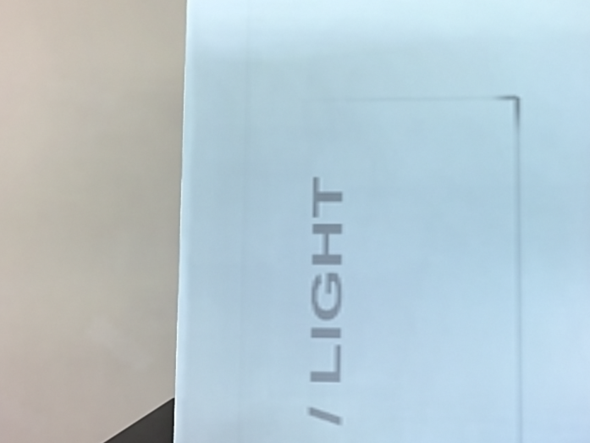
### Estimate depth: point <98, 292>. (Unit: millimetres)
282 millimetres

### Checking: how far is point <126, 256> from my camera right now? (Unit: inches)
11.1 inches

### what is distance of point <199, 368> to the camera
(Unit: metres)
0.088 metres

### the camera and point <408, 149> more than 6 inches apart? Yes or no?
no

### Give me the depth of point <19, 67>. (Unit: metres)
0.289 metres

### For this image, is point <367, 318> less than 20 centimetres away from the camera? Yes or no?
yes

